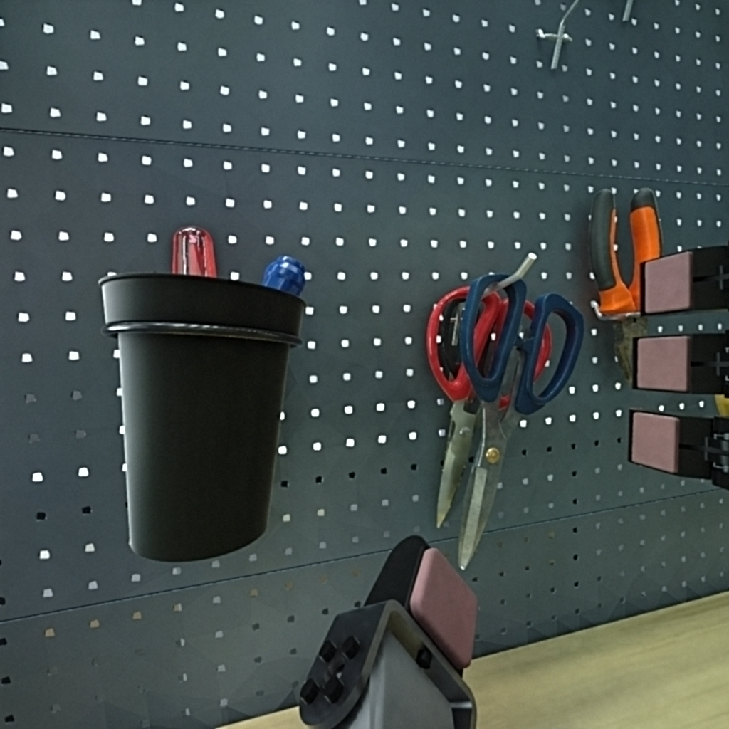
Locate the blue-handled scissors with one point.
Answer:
[495,431]

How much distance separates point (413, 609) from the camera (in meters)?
0.088

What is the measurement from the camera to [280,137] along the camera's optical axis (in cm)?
24.6

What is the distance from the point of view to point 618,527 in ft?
1.061

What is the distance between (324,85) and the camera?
0.828 feet

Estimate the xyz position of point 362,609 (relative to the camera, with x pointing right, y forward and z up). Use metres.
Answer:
(0.000, 0.089, -0.062)

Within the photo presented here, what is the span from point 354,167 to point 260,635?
348 millimetres

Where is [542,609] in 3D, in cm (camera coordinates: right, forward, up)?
(15.6, 30.7, -21.5)

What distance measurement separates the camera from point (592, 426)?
0.314 metres

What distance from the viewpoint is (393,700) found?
7.1cm

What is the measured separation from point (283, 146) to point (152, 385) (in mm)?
196

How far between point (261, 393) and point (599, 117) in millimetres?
371

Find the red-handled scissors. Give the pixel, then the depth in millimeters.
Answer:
[458,393], 247 millimeters

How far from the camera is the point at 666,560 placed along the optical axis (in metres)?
0.338

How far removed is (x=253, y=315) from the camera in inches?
5.77

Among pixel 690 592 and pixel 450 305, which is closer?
pixel 450 305

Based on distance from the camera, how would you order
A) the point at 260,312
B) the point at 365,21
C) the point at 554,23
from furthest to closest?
the point at 554,23
the point at 365,21
the point at 260,312

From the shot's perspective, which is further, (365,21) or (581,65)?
(581,65)
